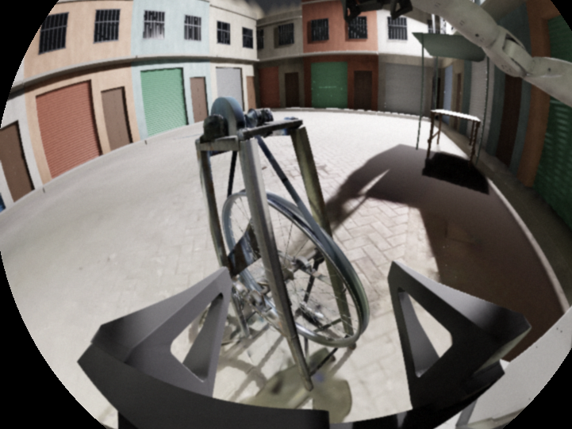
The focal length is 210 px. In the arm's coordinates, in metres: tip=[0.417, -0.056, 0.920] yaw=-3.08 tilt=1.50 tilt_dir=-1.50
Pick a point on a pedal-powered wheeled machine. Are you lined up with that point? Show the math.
Pedal-powered wheeled machine: pixel (232, 132)
Going straight down, the gripper lands at: (311, 412)
Error right in the picture ≈ -0.150 m
Error up in the picture ≈ 0.330 m
Picture right, in the arm's axes = (cos(yaw), sin(yaw)) = (cos(-3.08), sin(-3.08)) = (-0.998, -0.062)
Picture up, in the arm's axes = (-sin(yaw), cos(yaw)) = (0.062, -0.998)
Move = error right · picture right + error up · picture up = -0.150 · (-0.998, -0.062) + 0.330 · (0.062, -0.998) = (0.170, -0.320) m
Goal = tip + move = (0.417, -0.056) + (0.170, -0.320) = (0.587, -0.376) m
Distance to move = √(0.170² + (-0.320)²) = 0.362 m
Lined up (within 0.02 m)? 0.362 ≥ 0.02, so no
